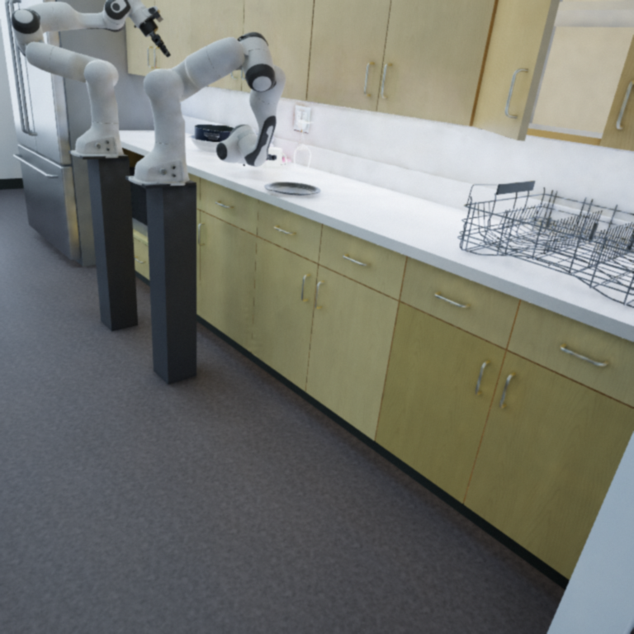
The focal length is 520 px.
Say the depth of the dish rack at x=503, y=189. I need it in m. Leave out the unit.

1.56

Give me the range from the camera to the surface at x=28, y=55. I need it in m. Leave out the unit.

2.16

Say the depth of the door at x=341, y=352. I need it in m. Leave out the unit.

1.90

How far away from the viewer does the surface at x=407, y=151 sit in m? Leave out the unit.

2.18

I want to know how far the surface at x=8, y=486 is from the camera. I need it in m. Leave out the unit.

1.67

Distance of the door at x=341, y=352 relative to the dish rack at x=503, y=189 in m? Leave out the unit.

0.77

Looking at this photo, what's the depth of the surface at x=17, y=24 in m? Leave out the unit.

2.11

